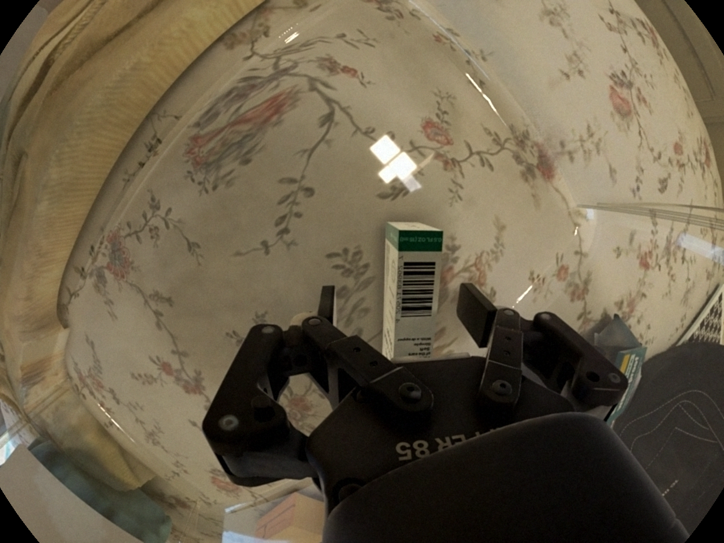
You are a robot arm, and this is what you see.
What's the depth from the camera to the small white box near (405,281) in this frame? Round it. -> 14 cm
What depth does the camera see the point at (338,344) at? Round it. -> 9 cm
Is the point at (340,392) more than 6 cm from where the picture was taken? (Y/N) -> Y
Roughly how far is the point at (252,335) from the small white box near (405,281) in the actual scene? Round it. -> 7 cm
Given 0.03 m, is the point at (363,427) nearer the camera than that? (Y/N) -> N
